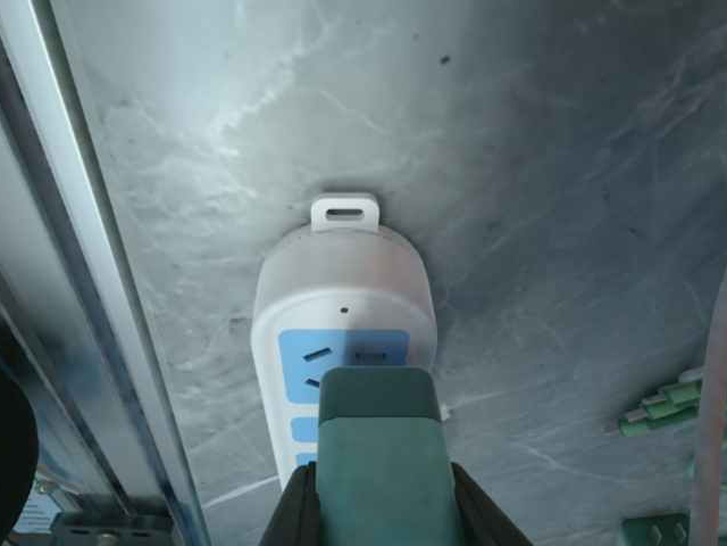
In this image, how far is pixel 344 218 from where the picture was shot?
109 millimetres

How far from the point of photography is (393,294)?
9.5cm

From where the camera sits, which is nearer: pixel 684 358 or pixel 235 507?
pixel 684 358

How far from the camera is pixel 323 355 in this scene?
4.28 inches

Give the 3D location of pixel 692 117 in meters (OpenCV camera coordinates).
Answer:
(0.079, -0.037, 0.103)

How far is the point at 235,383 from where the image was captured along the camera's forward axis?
16.8 centimetres

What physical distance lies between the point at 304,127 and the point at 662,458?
0.25 meters

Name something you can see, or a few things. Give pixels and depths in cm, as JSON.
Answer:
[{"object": "white charging cable", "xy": [702, 498], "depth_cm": 7.3}]

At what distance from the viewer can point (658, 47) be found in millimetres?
93

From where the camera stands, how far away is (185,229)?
0.385 feet

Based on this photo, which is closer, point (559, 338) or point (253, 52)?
point (253, 52)

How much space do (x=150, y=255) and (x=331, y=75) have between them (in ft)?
0.26

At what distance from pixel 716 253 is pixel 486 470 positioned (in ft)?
0.50

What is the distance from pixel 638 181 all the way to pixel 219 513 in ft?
0.94

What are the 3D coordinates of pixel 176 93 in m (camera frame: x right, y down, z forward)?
(-0.044, -0.042, 0.093)

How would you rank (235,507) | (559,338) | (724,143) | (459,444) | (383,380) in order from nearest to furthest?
(383,380) < (724,143) < (559,338) < (459,444) < (235,507)

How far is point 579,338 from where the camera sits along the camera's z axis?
0.510 ft

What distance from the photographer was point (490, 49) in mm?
91
